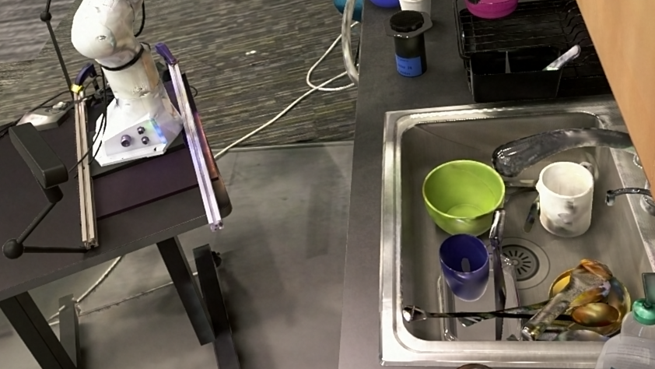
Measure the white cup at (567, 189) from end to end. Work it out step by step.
Actual size ≈ 13.3 cm
Opposite edges: (567, 162), (567, 237)
Apparent size = 237 - 162 = 75 px
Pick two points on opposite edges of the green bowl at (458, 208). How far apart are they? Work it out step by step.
Actual size ≈ 13.7 cm
Opposite edges: (424, 198), (503, 198)
Apparent size = 503 - 424 = 79 px
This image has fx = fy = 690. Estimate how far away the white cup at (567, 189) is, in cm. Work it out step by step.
Depth = focal length · actual size / apparent size = 690 · 13.3 / 75 = 122.4 cm
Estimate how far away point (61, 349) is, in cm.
195.0
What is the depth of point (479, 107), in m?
1.358
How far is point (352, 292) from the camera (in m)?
1.095
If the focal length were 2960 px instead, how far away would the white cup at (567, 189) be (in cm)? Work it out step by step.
Depth = focal length · actual size / apparent size = 2960 · 13.3 / 75 = 524.9 cm
